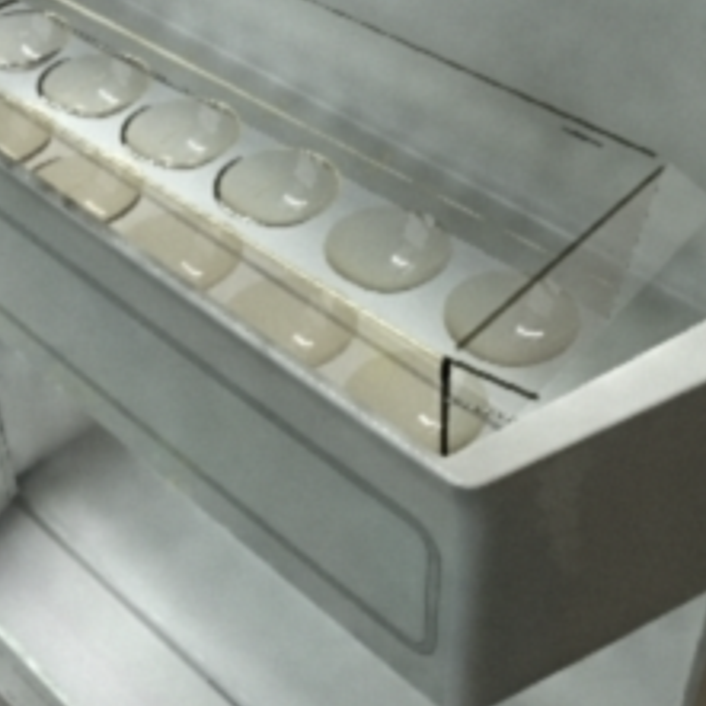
Looking through the camera, the surface at (7, 464) is about 0.765m away.
The surface at (311, 637) appears at a camera distance of 0.709m.
Depth comparison of the surface at (531, 432) and the surface at (522, 672): the farther is the surface at (522, 672).
Measured point to point, the surface at (311, 637) and the surface at (656, 512) are 0.438m apart.
The surface at (637, 528) sits 0.299m from the camera.
